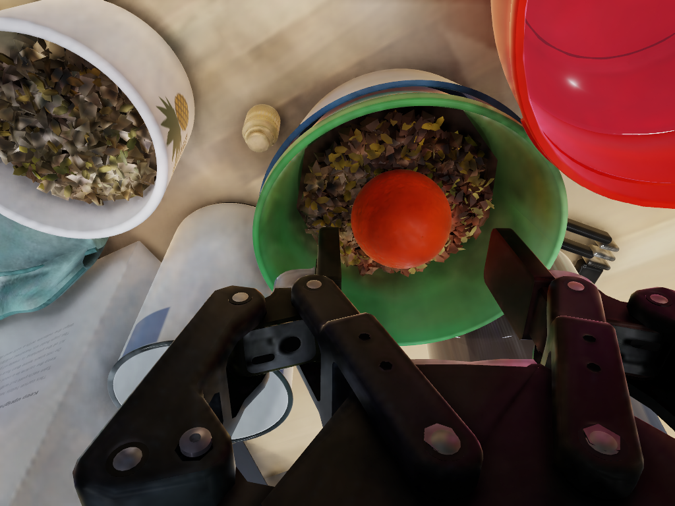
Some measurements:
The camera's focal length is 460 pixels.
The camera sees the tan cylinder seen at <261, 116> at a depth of 19.8 cm.
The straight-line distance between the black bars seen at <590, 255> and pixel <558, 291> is 16.2 cm.
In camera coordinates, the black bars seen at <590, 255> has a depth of 25.7 cm.
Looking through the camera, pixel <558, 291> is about 11.8 cm away.
